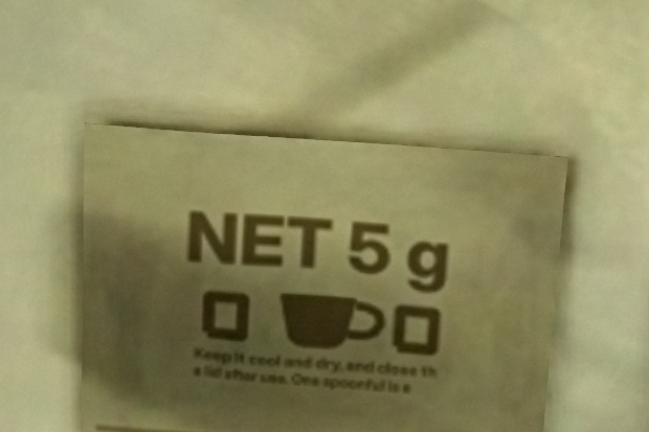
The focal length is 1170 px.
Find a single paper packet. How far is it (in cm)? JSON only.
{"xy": [237, 288], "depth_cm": 15.4}
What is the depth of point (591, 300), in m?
0.158
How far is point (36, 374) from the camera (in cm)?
16.1
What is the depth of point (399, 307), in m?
0.155
